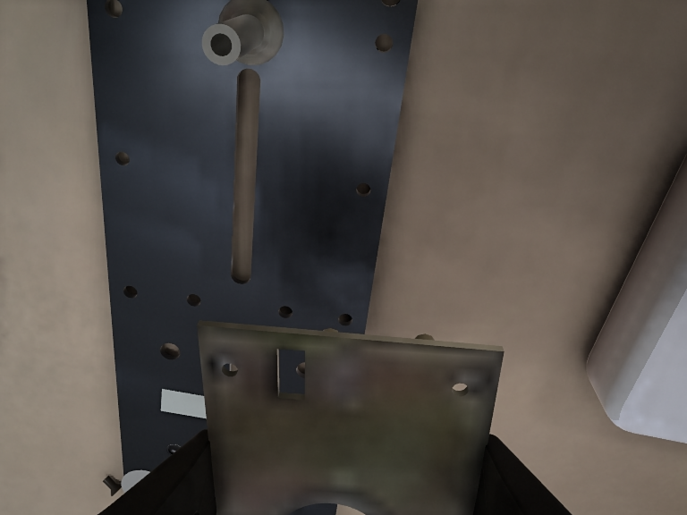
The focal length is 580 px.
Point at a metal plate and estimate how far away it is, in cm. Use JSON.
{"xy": [395, 425], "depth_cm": 10.0}
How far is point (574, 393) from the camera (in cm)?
17.5
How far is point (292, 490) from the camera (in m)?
0.109
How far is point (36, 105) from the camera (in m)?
0.145
